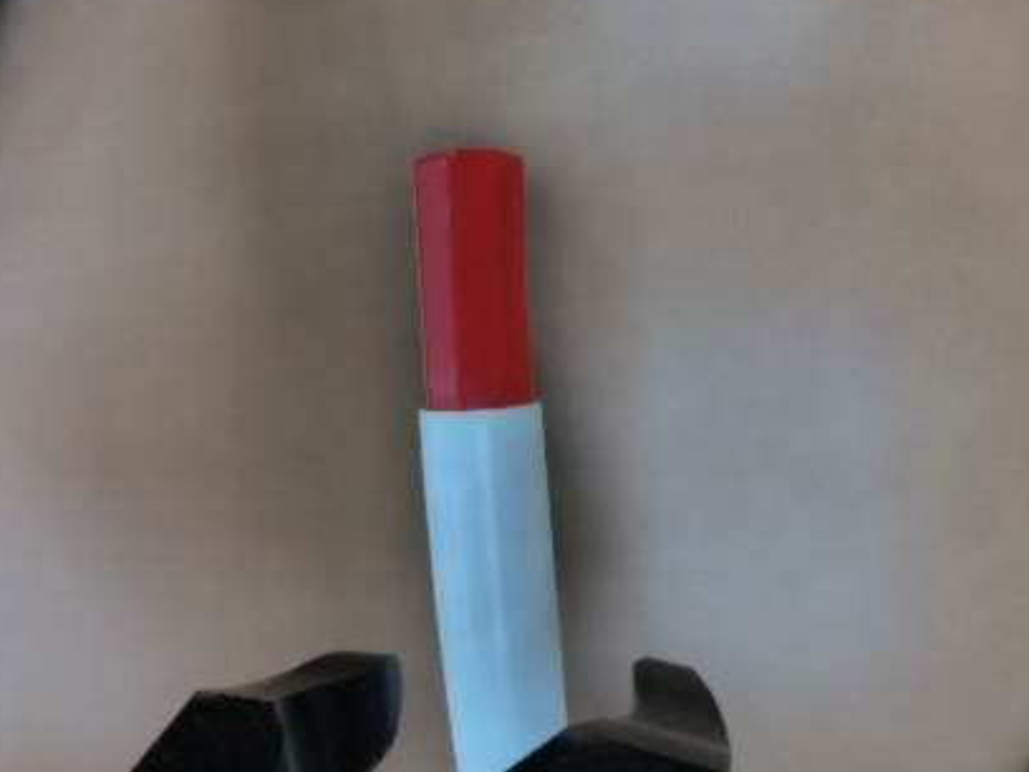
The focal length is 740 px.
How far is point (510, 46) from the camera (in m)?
0.107
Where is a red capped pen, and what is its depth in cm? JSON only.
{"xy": [485, 455], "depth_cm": 9.4}
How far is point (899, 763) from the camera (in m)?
0.114
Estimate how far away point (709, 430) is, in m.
0.110
